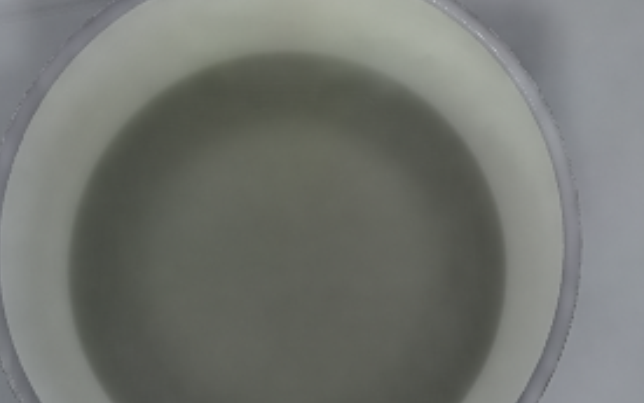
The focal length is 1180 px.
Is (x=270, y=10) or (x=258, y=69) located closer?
(x=270, y=10)

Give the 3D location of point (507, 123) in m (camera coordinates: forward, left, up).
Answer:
(0.186, -0.029, 0.012)

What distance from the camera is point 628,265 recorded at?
251 mm

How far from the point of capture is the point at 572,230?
16.1 centimetres

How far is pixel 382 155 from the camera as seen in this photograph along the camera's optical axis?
247 mm

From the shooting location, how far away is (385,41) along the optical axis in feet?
0.68

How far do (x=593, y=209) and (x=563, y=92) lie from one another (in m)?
0.03

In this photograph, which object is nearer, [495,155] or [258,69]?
[495,155]

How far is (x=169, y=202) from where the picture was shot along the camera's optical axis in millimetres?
245

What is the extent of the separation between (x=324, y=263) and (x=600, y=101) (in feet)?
0.23

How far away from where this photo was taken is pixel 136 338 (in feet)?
0.79

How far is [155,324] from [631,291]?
0.10 metres

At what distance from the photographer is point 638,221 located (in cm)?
25.2

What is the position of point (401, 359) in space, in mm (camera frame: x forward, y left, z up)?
(243, -16, -32)

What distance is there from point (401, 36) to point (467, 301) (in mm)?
68

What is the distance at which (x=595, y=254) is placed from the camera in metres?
0.25

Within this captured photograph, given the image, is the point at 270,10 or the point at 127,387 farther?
the point at 127,387
